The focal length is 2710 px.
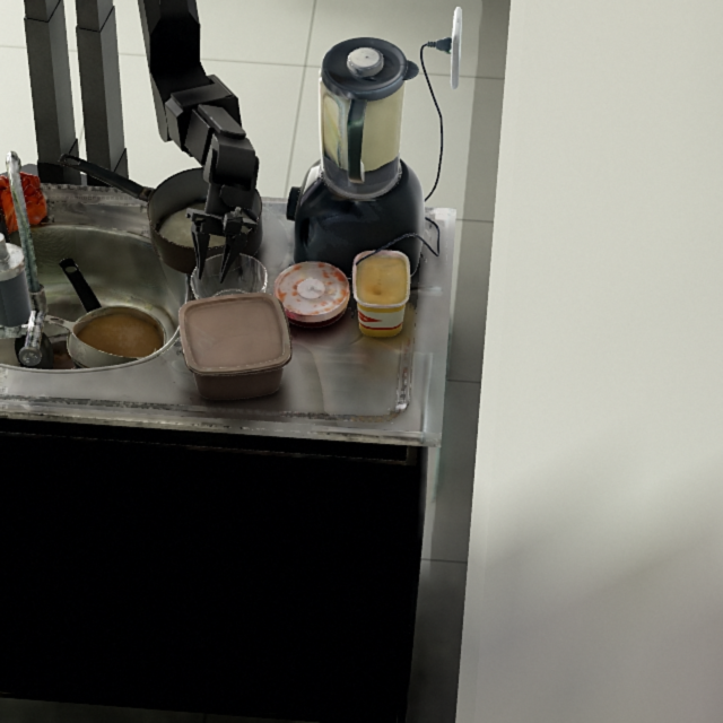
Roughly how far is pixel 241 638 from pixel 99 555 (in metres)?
0.298

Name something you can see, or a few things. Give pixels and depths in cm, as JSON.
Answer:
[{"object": "container", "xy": [231, 388], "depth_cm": 416.8}, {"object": "round lid", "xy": [320, 306], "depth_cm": 428.9}, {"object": "yellow margarine tub", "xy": [375, 276], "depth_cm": 427.7}, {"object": "blender jug", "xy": [374, 166], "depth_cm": 422.9}]

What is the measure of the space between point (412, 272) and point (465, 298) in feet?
3.745

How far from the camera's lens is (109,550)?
4.370 metres

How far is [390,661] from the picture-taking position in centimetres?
452.1

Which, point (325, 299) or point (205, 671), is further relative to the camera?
point (205, 671)

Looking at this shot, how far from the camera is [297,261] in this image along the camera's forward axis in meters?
4.377

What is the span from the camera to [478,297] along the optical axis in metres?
5.510

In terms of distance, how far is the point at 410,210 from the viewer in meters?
4.300

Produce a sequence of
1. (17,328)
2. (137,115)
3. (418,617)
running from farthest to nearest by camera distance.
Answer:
(137,115) → (418,617) → (17,328)

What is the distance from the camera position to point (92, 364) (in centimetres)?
431.0

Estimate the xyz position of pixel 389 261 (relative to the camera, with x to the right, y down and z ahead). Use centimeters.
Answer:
(4.4, -15.9, 429.8)

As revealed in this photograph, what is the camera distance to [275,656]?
178.72 inches

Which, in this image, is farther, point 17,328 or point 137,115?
point 137,115

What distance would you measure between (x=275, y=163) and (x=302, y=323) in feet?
5.025

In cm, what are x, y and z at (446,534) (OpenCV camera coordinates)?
(16.0, 32.5, 508.4)

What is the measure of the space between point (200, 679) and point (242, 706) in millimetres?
98

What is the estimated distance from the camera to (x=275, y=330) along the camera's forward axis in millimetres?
4190
